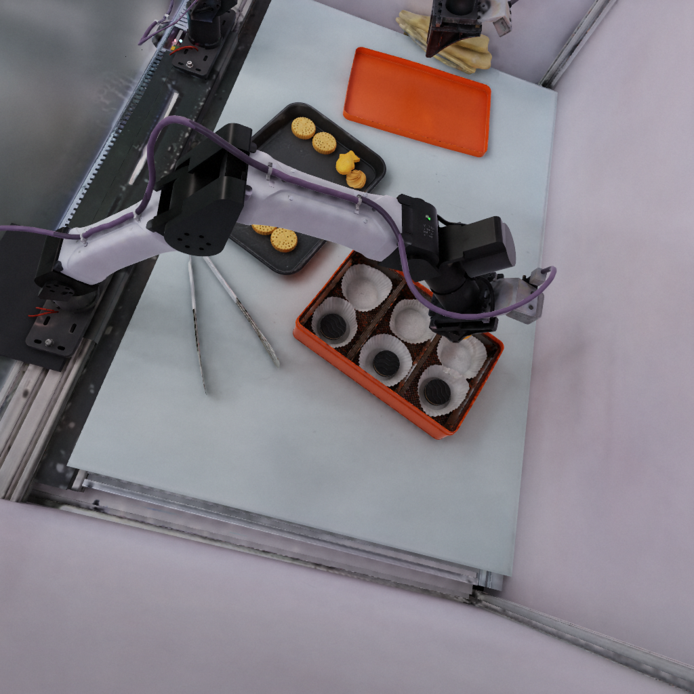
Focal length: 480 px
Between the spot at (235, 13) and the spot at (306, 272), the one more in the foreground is the spot at (306, 272).
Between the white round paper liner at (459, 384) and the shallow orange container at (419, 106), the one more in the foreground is the white round paper liner.
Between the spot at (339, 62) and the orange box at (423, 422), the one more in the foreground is the orange box at (423, 422).
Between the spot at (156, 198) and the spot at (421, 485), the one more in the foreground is the spot at (156, 198).
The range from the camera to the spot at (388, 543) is 0.745 metres.
